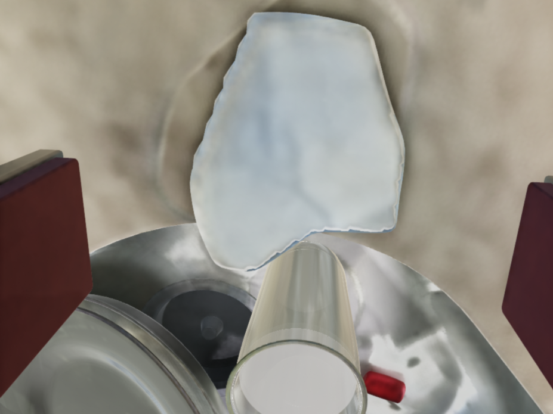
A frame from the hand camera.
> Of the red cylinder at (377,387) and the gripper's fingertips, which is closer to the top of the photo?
the gripper's fingertips
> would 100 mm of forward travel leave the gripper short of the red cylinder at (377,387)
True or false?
true
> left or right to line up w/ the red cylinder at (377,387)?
right
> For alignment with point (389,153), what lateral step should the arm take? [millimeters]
21 mm right
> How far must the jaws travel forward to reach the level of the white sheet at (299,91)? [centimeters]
4.1 cm
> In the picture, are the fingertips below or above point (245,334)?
above
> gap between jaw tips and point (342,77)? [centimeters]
4.8 cm
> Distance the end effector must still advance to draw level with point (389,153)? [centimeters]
4.5 cm
